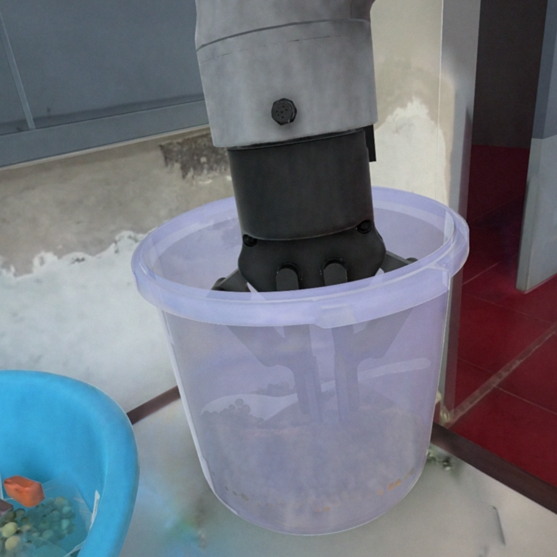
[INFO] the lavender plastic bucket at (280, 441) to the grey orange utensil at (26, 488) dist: 139 mm
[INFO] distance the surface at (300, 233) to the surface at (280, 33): 89 mm
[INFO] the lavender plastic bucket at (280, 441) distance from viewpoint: 263 mm
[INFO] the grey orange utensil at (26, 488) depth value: 267 mm
